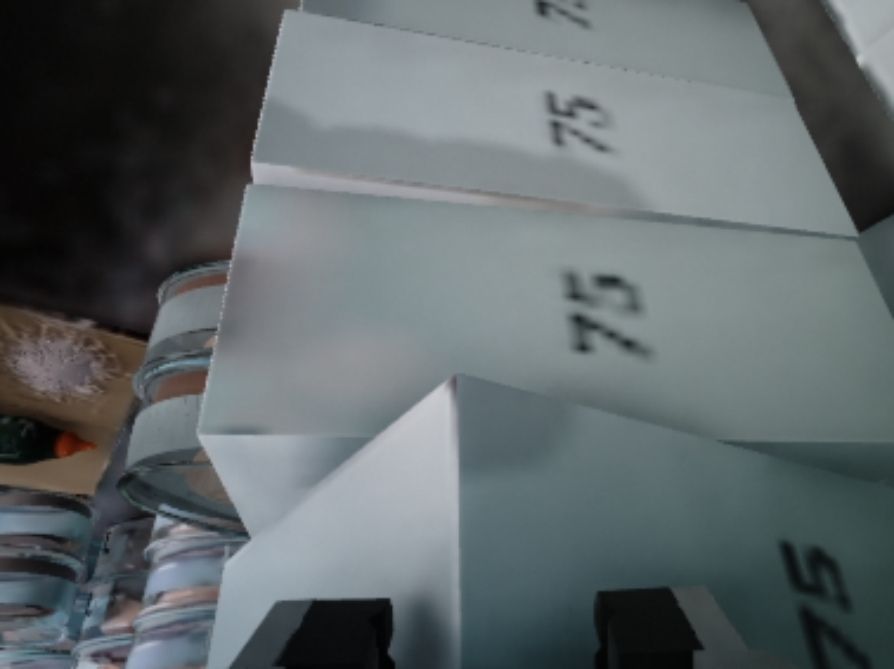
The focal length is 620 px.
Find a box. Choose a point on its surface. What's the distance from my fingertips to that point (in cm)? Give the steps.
Where the fingertips would meet: at (495, 637), depth ≈ 8.7 cm
Box: at (464, 95), depth ≈ 17.9 cm
Forward = object depth − fingertip depth = 17.9 − 8.7 = 9.2 cm
Right of the fingertips ≈ -1.3 cm
Down from the fingertips ≈ -11.0 cm
Distance = √(forward² + right² + down²) = √(9.2² + (-1.3)² + (-11.0)²) = 14.4 cm
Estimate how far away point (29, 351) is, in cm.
41.6
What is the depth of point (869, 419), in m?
0.149
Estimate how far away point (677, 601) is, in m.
0.079
